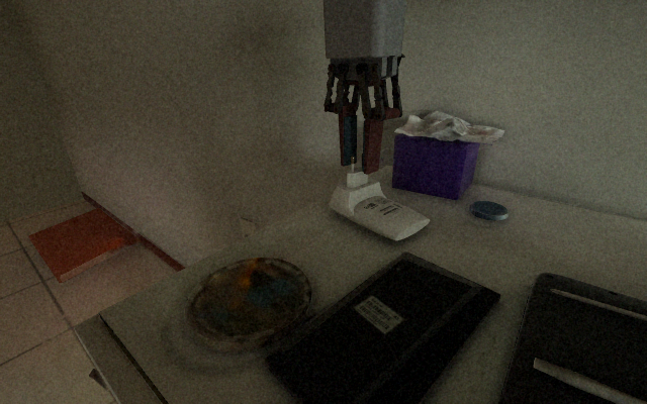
<question>Can you tell if the purple box at column 429, row 158 is closer to the camera than the surface at column 365, row 49?
[A] No
[B] Yes</question>
<answer>[A]</answer>
<question>What's the range from the camera to the crumpled white wrapping at column 463, row 132?
[A] 16 in
[B] 25 in</question>
<answer>[A]</answer>
<question>The white plug charger at column 361, row 201 vs the black laptop battery at column 325, row 359: is the first one nearer the camera?
[A] Yes
[B] No</question>
<answer>[B]</answer>
<question>Tell me which of the blue disc at column 475, row 208 and the round coaster at column 274, row 286 is more distant from the lens.
[A] the blue disc
[B] the round coaster</question>
<answer>[A]</answer>
<question>The surface at column 426, row 277 is it farther from camera than the surface at column 438, row 321?
[A] No
[B] Yes</question>
<answer>[B]</answer>
